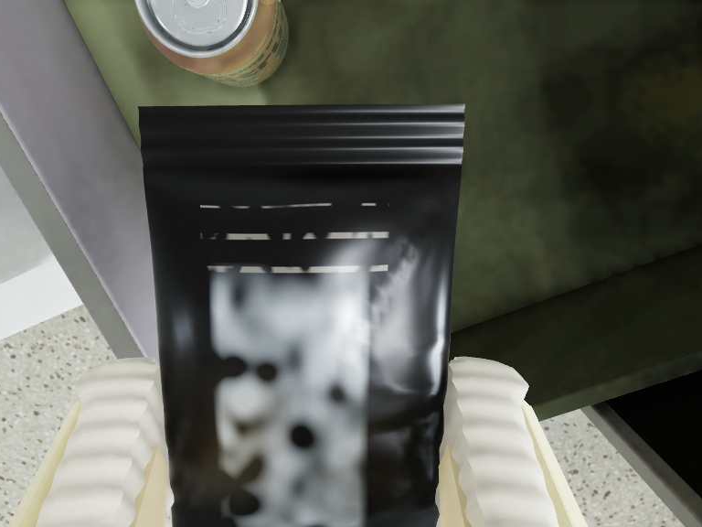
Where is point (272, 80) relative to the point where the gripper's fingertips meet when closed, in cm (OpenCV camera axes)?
(-4.3, -15.1, 20.3)

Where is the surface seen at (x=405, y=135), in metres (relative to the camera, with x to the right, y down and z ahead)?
(0.011, -0.027, 0.096)

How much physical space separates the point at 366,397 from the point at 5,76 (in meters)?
0.231

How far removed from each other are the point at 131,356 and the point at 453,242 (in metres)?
0.200

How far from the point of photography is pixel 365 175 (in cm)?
9.4

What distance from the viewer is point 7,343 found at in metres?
0.995

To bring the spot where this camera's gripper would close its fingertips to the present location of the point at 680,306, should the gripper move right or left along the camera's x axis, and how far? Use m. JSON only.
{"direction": "right", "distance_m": 0.222}

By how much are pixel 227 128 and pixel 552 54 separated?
0.300 metres

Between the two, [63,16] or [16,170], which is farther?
[63,16]

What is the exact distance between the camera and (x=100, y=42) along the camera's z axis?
0.972 ft

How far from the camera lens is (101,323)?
225 mm

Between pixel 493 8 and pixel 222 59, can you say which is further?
pixel 493 8

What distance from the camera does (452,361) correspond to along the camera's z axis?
0.335 feet

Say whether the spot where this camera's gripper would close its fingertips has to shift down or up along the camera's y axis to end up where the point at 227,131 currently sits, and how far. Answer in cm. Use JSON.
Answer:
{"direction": "up", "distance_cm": 5.1}

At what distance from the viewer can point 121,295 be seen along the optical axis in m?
0.230

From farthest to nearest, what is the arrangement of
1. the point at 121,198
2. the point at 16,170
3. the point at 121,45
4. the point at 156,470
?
the point at 121,45 → the point at 121,198 → the point at 16,170 → the point at 156,470

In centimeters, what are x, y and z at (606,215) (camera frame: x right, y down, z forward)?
(19.0, -3.6, 35.5)

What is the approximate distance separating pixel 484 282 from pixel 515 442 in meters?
0.293

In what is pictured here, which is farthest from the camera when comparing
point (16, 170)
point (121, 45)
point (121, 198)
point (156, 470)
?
point (121, 45)

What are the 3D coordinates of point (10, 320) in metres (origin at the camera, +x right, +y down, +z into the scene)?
(-0.527, 0.088, 0.661)

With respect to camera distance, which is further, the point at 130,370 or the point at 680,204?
the point at 680,204

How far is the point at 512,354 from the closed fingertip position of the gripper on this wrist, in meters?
0.250

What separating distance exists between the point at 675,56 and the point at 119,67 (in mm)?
379

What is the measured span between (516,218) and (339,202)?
0.290 metres

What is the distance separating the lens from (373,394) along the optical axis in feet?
0.308

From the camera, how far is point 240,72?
0.233m

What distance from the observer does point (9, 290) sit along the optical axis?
2.124 ft
